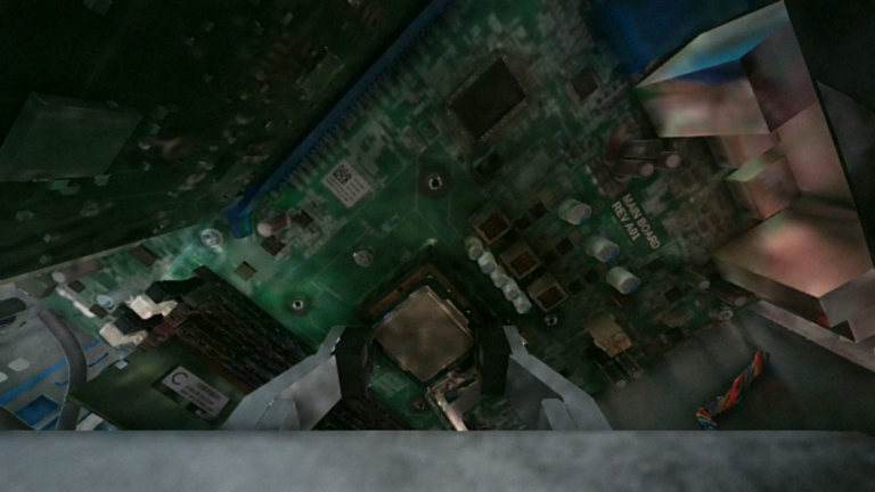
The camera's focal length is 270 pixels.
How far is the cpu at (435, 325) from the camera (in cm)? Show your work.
True size ≈ 3.7 cm
Edge pixels: (392, 362), (461, 304)
Size in the image = √((461 - 392)² + (362 - 304)²) = 90 px
Depth = focal length · true size / size in the image = 270 · 3.7 / 90 = 11.1 cm
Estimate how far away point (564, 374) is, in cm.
12.3
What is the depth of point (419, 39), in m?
0.079
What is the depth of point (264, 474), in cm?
4.6
